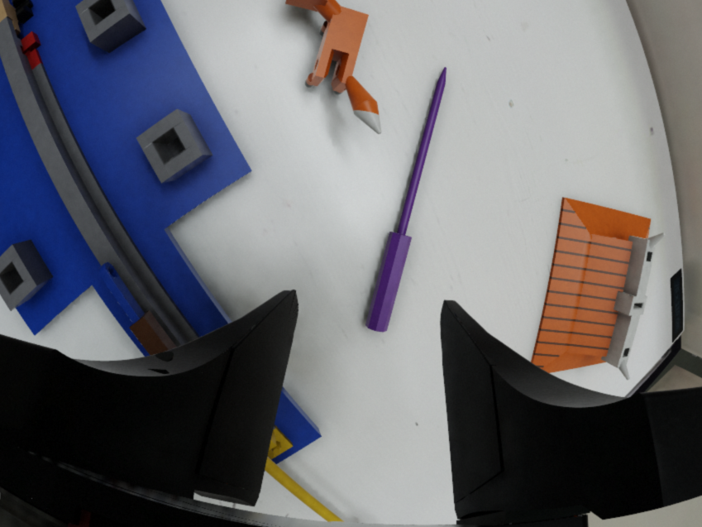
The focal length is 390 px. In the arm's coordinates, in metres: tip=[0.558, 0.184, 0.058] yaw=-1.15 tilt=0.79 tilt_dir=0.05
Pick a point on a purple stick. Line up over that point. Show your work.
Purple stick: pixel (393, 256)
Spot straight below the gripper: (314, 241)
Offset right in the picture ≈ 0.049 m
Offset up in the picture ≈ -0.006 m
Picture right, in the arm's axes = (cos(yaw), sin(yaw)) = (cos(-1.15), sin(-1.15)) = (0.408, -0.913)
Picture up, in the arm's axes = (-sin(yaw), cos(yaw)) = (0.913, 0.408)
Move = offset right × picture right + offset up × picture up = 0.049 × (0.408, -0.913) + (-0.006) × (0.913, 0.408) = (0.015, -0.047) m
Goal = tip + move = (0.558, 0.184) + (0.015, -0.047) = (0.573, 0.137) m
Distance to move = √(0.015² + (-0.047)²) = 0.049 m
Lined up before moving (within 0.02 m)? 0.049 ≥ 0.02, so no
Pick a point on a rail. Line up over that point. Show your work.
Rail: pixel (74, 191)
Spot straight below the gripper: (314, 241)
Offset right in the picture ≈ -0.142 m
Offset up in the picture ≈ 0.034 m
Picture right, in the arm's axes = (cos(yaw), sin(yaw)) = (cos(-1.15), sin(-1.15)) = (0.408, -0.913)
Picture up, in the arm's axes = (-sin(yaw), cos(yaw)) = (0.913, 0.408)
Move = offset right × picture right + offset up × picture up = -0.142 × (0.408, -0.913) + 0.034 × (0.913, 0.408) = (-0.027, 0.144) m
Goal = tip + move = (0.558, 0.184) + (-0.027, 0.144) = (0.531, 0.328) m
Distance to move = √((-0.027)² + 0.144²) = 0.147 m
Lined up before moving (within 0.02 m)? 0.147 ≥ 0.02, so no
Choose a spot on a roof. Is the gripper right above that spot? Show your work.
Roof: pixel (587, 234)
Spot straight below the gripper: (314, 241)
Offset right in the picture ≈ 0.230 m
Offset up in the picture ≈ 0.014 m
Picture right, in the arm's axes = (cos(yaw), sin(yaw)) = (cos(-1.15), sin(-1.15)) = (0.408, -0.913)
Picture up, in the arm's axes = (-sin(yaw), cos(yaw)) = (0.913, 0.408)
Move = offset right × picture right + offset up × picture up = 0.230 × (0.408, -0.913) + 0.014 × (0.913, 0.408) = (0.107, -0.204) m
Goal = tip + move = (0.558, 0.184) + (0.107, -0.204) = (0.665, -0.020) m
Distance to move = √(0.107² + (-0.204)²) = 0.230 m
Lined up (within 0.02 m)? 0.230 ≥ 0.02, so no
